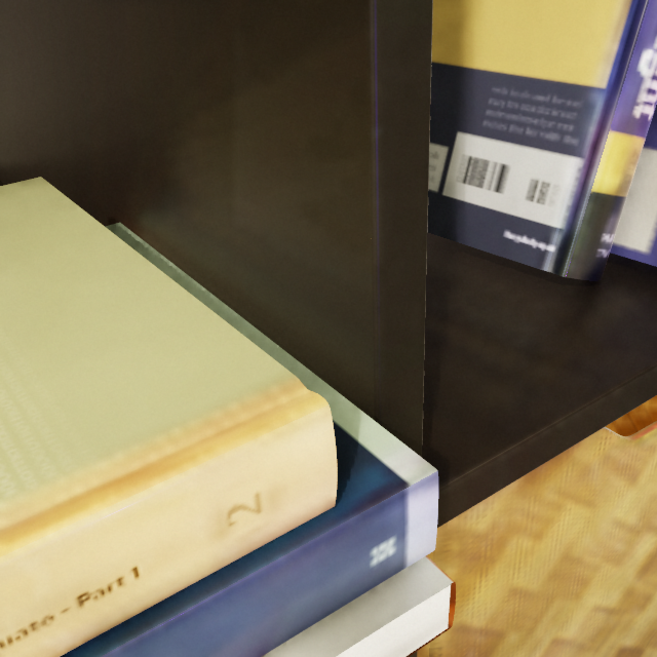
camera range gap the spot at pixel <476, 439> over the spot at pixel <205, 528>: 0.104m
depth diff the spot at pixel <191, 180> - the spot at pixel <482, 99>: -0.086m
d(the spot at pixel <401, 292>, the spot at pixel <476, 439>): 0.077m
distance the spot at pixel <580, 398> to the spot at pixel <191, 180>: 0.143m
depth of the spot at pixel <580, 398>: 0.253m
